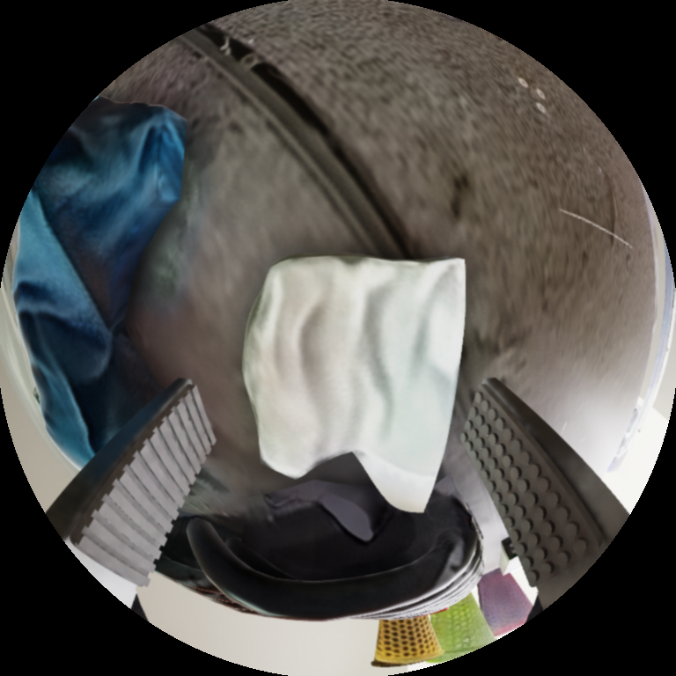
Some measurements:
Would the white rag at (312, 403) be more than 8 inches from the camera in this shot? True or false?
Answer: False
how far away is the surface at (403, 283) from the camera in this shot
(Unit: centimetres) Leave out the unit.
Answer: 6.9
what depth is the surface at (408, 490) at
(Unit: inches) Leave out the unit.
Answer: 3.0
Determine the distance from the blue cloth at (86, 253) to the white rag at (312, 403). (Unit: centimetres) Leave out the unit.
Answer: 11.0
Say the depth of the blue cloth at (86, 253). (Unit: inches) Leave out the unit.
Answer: 1.9
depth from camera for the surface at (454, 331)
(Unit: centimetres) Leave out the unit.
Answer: 7.1
